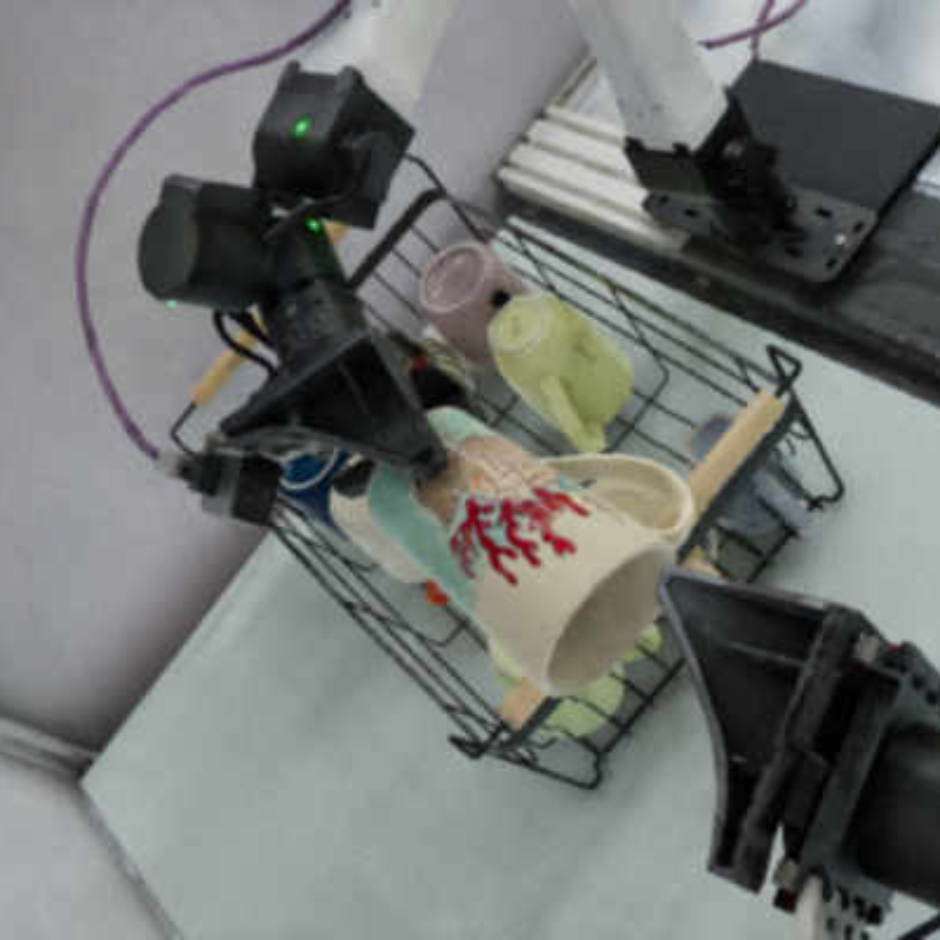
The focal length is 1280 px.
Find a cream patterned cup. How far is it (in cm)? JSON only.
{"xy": [553, 555], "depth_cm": 58.7}
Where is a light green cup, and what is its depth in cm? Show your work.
Pixel: (544, 334)
Edge pixels: (500, 311), (617, 413)
Size in pixels = sqrt((617 - 500)^2 + (413 - 311)^2) = 155 px
Real size ≈ 12.9 cm
Distance = focal length * real size / size in pixels = 1280 * 12.9 / 155 = 106.5 cm
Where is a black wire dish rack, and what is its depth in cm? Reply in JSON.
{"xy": [727, 461], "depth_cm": 76.1}
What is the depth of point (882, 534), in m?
0.894
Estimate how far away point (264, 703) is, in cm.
116.3
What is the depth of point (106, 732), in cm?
131.0
